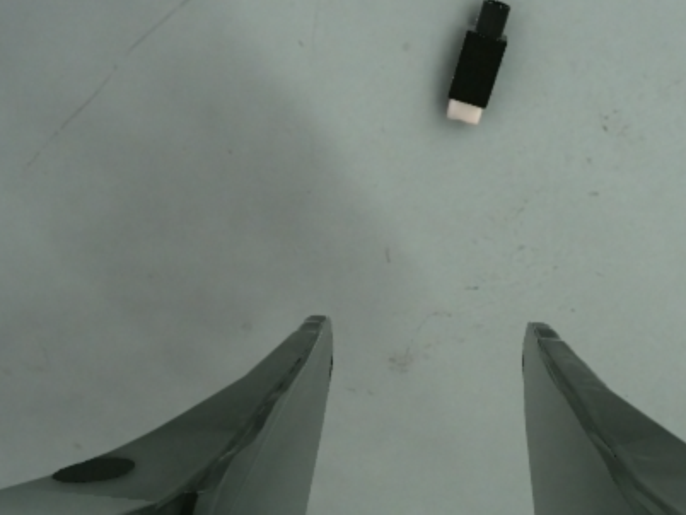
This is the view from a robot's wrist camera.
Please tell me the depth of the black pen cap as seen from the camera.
203 mm
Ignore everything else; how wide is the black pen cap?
14 mm
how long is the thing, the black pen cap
41 mm
